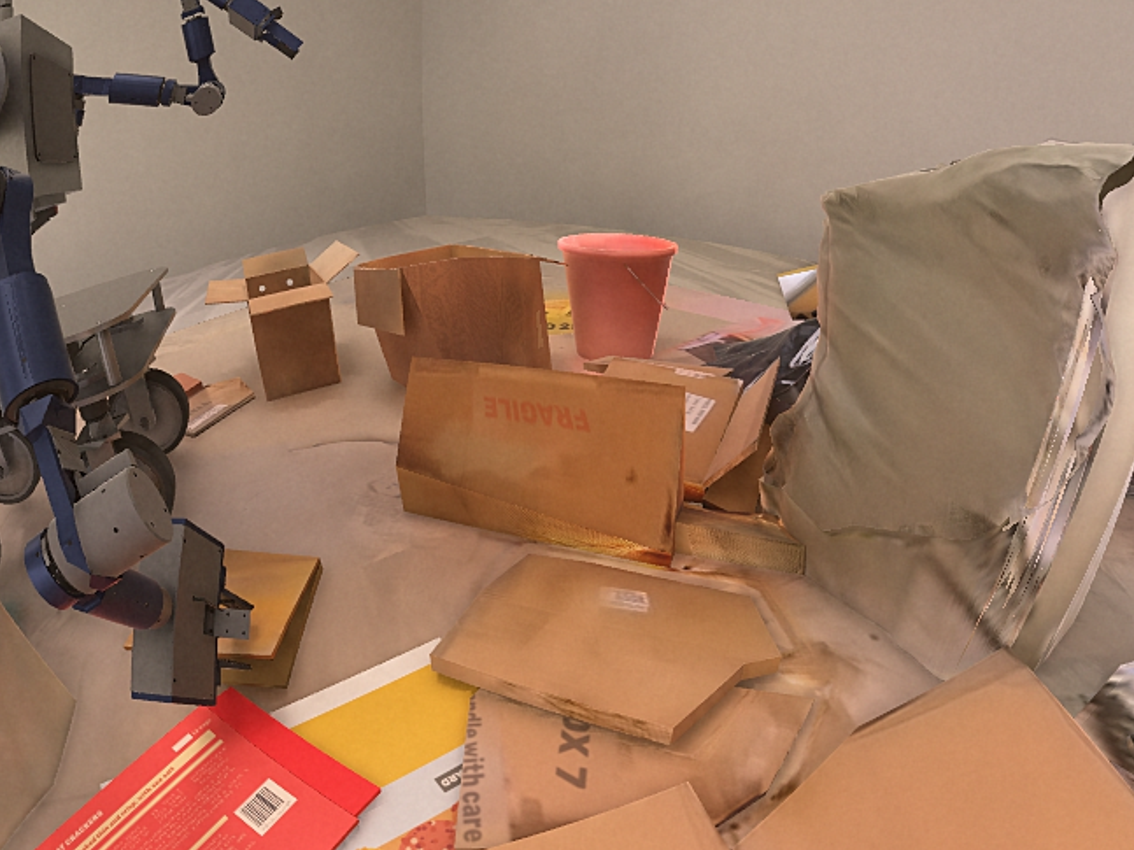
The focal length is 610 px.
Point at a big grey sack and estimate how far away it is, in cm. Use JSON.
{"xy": [1080, 251], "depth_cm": 35.8}
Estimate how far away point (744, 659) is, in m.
0.599
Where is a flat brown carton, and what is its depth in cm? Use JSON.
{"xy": [610, 665], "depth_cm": 58.6}
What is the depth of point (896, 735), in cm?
48.5
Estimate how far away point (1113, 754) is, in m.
0.449
